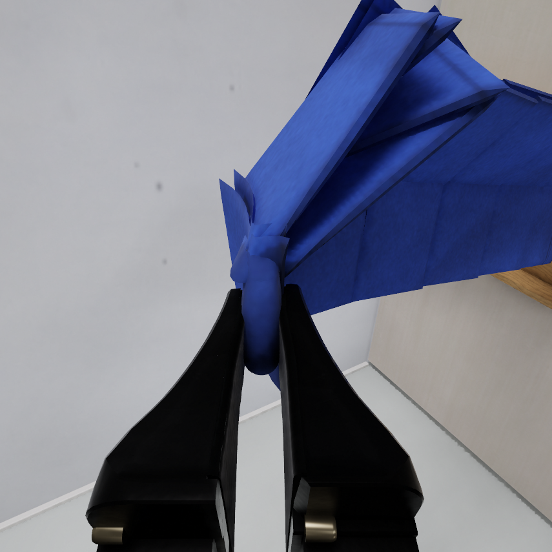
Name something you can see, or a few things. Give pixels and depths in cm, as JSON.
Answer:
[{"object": "blue cloth", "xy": [388, 104], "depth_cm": 14.8}]

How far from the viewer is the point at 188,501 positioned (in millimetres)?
73

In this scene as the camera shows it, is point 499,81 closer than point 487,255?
Yes

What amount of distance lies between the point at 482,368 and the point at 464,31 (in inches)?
19.41

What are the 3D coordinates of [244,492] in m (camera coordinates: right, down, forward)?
(-0.049, 0.330, 0.638)

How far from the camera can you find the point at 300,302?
0.426 ft

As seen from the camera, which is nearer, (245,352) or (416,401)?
(245,352)

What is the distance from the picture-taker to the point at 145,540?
0.281 ft

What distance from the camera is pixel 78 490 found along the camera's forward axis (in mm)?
616

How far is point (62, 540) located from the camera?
1.857 feet

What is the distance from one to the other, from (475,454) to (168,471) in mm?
766

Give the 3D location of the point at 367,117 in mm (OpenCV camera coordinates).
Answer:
(28, -49, 122)

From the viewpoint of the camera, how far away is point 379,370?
883 mm

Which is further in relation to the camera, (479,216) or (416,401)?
(416,401)

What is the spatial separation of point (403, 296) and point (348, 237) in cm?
55.1

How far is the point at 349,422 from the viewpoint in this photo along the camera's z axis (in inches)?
3.59

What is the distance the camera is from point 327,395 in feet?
0.324
